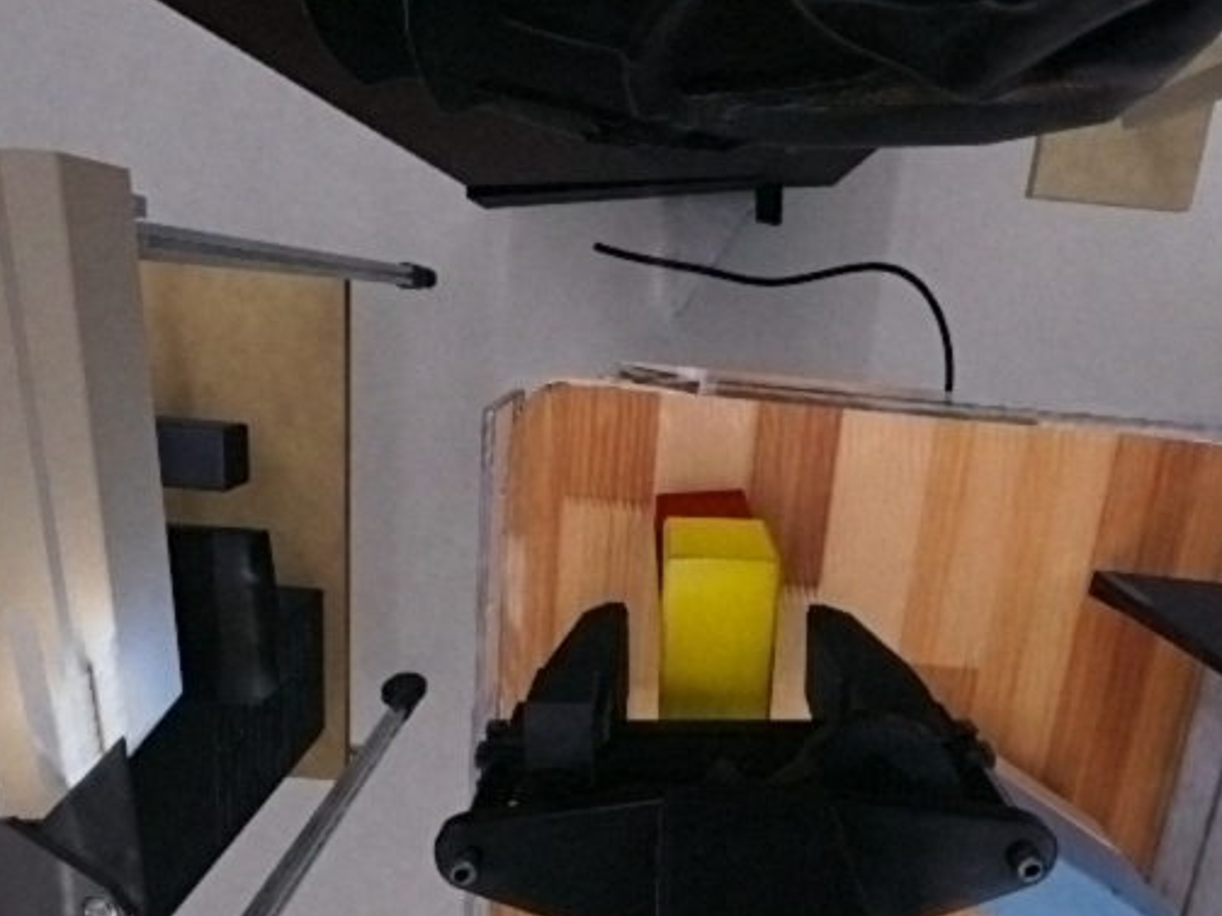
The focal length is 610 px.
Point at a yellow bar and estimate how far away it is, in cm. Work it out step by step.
Pixel: (734, 574)
Edges: (661, 617), (777, 621)
Apparent size = √((777 − 661)² + (621 − 617)²) = 116 px
Actual size ≈ 2.8 cm
Depth = focal length × actual size ÷ apparent size = 610 × 2.8 ÷ 116 = 14.7 cm
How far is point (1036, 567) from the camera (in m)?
0.210
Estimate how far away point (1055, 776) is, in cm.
22.4
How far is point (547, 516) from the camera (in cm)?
20.8
